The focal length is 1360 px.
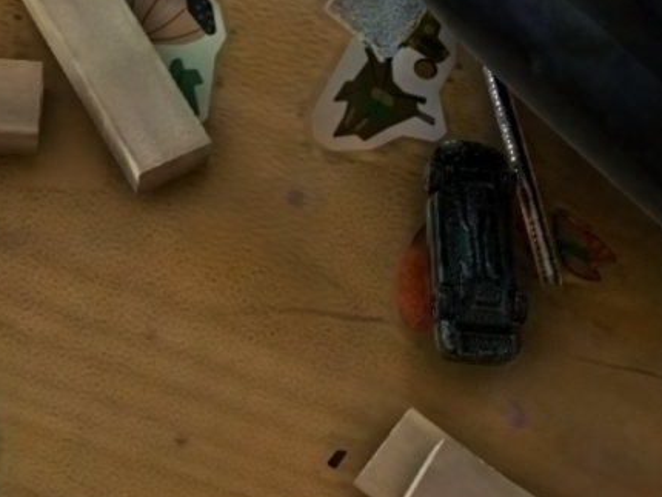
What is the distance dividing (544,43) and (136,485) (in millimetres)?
165

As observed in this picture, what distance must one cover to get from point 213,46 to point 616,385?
163 mm

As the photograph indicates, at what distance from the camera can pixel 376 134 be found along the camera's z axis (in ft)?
1.408

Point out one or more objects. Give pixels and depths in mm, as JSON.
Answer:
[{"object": "black toy car", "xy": [462, 250], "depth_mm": 396}, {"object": "spoon", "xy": [541, 234], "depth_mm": 418}, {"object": "wooden block", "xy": [68, 10], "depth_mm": 410}]

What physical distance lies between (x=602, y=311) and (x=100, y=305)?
0.153 m

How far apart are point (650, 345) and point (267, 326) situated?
11.9 cm

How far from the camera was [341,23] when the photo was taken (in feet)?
1.455

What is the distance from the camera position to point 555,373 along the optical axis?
40.7cm

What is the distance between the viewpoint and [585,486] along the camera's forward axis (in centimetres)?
39.4

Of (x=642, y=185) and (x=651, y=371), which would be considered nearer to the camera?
(x=642, y=185)

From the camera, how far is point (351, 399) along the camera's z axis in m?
0.392

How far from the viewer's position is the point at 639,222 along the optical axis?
43.4 cm

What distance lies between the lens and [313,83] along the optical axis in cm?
43.3

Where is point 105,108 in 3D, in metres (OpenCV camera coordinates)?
(-0.066, -0.041, 0.399)

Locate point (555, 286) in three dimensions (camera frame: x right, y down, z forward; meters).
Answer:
(0.069, 0.012, 0.419)

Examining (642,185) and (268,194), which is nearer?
(642,185)

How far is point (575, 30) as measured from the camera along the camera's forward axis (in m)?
0.369

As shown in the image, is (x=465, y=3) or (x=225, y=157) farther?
(x=225, y=157)
